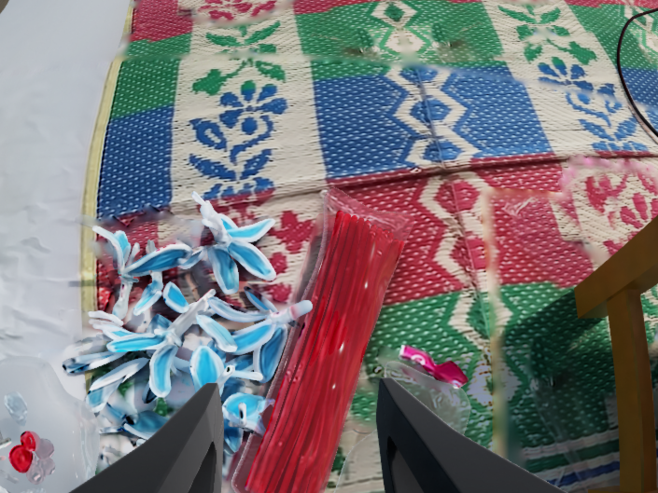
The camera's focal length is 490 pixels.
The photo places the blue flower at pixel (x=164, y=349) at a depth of 45.6cm.
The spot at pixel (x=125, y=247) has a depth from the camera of 49.1cm.
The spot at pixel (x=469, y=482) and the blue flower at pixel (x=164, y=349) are 44.0cm apart.
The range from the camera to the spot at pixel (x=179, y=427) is 8.3cm.
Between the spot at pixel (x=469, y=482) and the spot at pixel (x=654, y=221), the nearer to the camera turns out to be the spot at pixel (x=469, y=482).
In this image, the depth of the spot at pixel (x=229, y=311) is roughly 46.4cm.
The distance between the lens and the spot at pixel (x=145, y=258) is 48.2cm.
